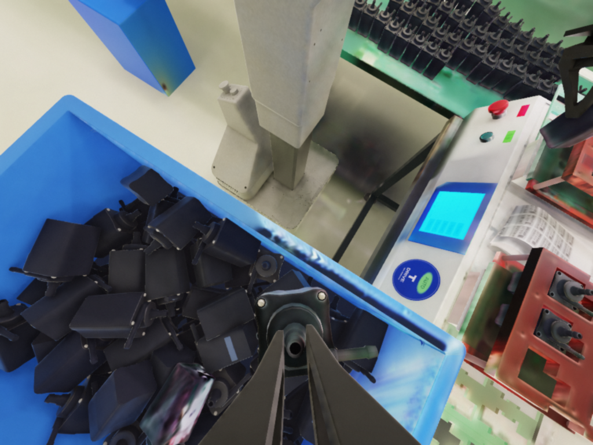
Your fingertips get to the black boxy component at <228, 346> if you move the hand 78 millimetres to the left, 140 millimetres down and 129 millimetres forward.
